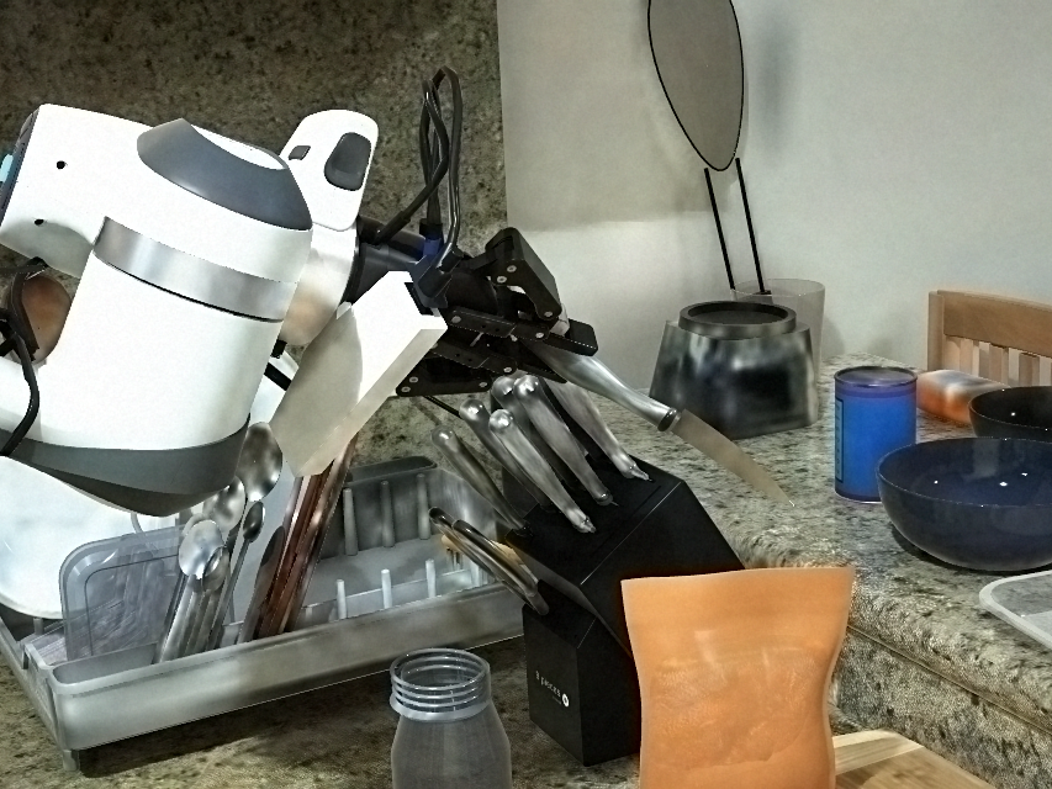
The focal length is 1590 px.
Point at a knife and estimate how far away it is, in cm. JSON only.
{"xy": [597, 379], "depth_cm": 97.1}
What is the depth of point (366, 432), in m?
1.702
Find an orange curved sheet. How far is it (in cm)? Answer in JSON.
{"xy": [756, 705], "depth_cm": 95.7}
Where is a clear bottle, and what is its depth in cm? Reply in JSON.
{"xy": [470, 755], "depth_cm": 87.1}
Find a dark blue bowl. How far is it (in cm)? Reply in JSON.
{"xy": [949, 512], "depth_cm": 120.3}
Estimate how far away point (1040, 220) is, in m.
2.100
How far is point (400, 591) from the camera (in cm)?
133.4
